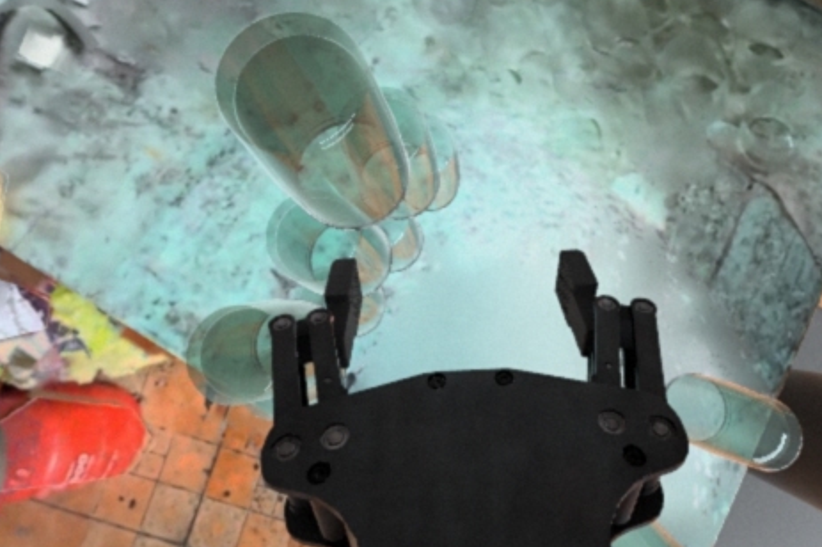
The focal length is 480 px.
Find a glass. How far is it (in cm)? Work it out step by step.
Location: (755, 437)
Edge pixels: (720, 456), (743, 387)
Span in pixels = √((743 - 720)² + (456 - 387)²) = 73 px
Real span ≈ 5.8 cm
Depth = focal length × real span / span in pixels = 480 × 5.8 / 73 = 38.1 cm
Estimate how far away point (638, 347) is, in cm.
12.7
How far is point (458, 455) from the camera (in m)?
0.100
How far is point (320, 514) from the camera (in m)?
0.100
